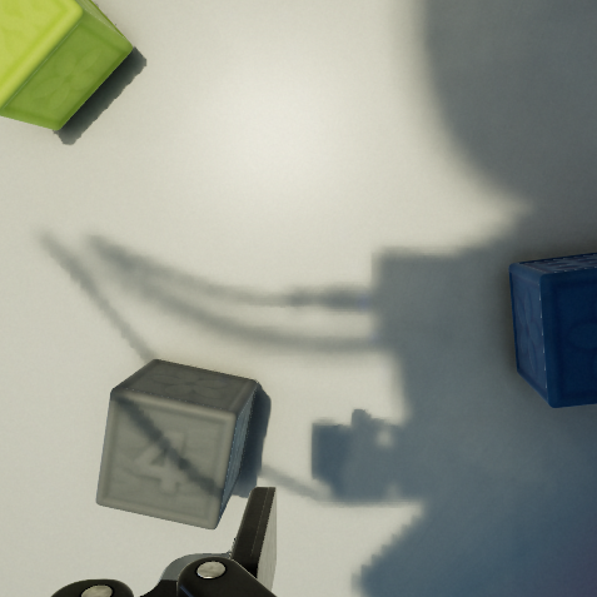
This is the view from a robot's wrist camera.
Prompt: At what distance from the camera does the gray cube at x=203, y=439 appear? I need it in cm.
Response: 25.0

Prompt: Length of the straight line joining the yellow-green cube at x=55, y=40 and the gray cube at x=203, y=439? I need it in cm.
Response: 16.3

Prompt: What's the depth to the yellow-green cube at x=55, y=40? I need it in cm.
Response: 23.3

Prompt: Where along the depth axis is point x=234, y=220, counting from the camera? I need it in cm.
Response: 29.0

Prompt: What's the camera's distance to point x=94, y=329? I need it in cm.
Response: 30.5

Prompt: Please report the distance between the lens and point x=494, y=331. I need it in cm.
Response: 28.5

